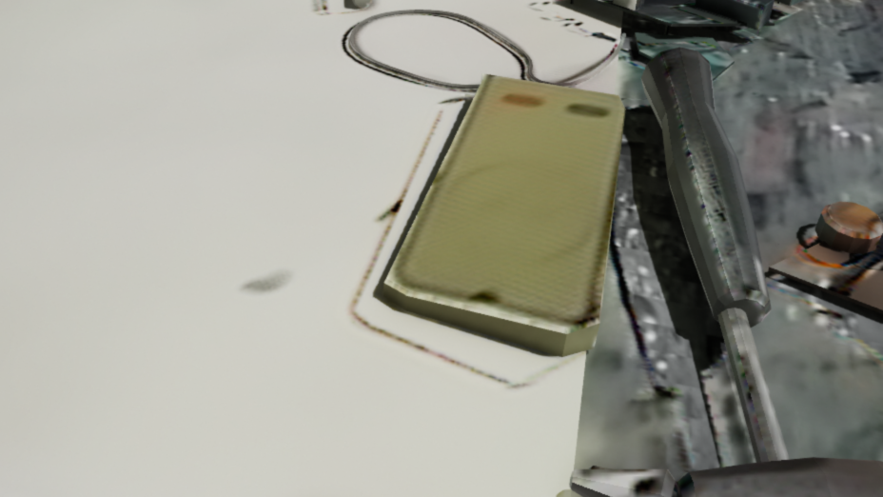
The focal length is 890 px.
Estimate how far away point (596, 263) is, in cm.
30.7
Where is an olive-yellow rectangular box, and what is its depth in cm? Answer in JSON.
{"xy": [548, 203], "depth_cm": 33.5}
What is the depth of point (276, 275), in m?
0.318
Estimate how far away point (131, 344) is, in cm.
29.0
